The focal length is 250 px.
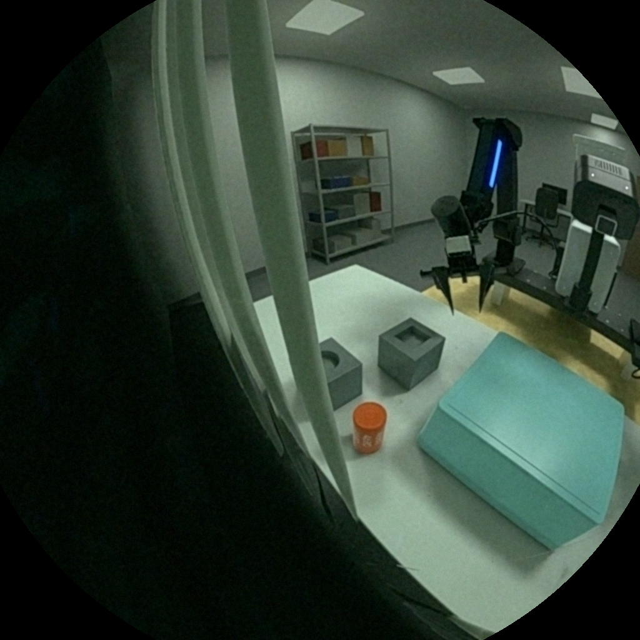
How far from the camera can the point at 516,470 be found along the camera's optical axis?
0.182 m

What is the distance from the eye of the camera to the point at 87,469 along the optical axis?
0.883 feet

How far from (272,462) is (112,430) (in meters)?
0.784

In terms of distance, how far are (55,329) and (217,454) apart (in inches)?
39.74

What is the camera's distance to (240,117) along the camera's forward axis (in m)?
0.053

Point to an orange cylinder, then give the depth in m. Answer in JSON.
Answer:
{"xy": [371, 425], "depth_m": 0.293}

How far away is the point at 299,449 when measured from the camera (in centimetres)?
110.0

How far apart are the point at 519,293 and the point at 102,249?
1786 mm

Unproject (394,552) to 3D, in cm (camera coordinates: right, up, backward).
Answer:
(9.3, -29.1, -20.2)

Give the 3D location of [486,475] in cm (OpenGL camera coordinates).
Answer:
(21.4, -20.0, -22.3)

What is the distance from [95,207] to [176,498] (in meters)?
1.347

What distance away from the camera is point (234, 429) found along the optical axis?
122.3cm

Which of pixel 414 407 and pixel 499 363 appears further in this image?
pixel 414 407

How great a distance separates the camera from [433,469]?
0.291m

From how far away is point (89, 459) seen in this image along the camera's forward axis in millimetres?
294

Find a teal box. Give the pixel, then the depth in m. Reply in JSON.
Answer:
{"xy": [564, 442], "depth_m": 0.174}

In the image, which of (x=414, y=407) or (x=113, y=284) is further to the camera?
(x=113, y=284)

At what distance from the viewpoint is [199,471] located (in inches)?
37.65

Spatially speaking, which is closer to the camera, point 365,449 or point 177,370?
point 365,449
